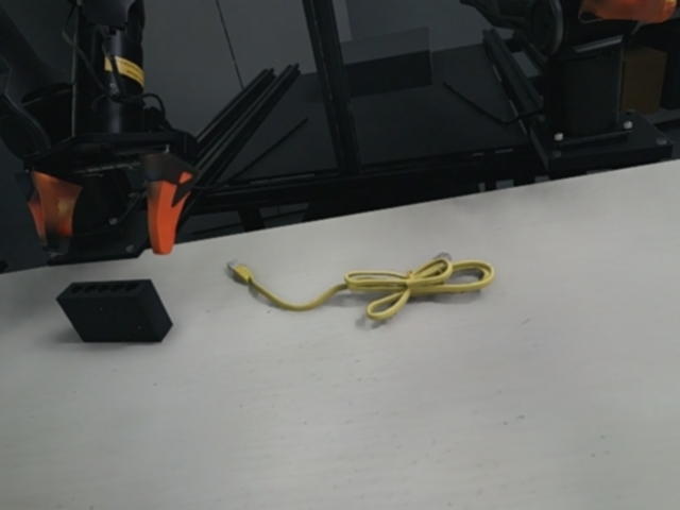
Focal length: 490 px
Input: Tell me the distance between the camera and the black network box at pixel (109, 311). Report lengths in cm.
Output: 41.8
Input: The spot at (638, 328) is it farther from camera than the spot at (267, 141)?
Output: no
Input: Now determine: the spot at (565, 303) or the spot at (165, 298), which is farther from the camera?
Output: spot at (165, 298)
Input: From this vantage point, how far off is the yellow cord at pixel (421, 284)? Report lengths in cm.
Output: 39.8
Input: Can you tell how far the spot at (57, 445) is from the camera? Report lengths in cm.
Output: 35.1
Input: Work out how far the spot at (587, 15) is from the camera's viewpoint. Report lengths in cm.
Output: 38.2
